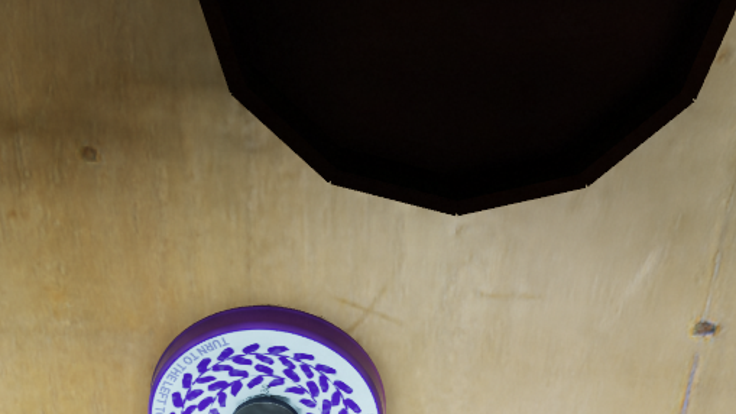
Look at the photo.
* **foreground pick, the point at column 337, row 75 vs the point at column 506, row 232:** point at column 337, row 75
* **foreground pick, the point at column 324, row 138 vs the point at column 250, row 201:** point at column 324, row 138
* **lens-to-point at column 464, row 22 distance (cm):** 12.8
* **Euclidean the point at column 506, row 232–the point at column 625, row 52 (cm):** 15.8
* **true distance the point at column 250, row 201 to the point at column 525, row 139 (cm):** 15.5
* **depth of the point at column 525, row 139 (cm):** 13.5
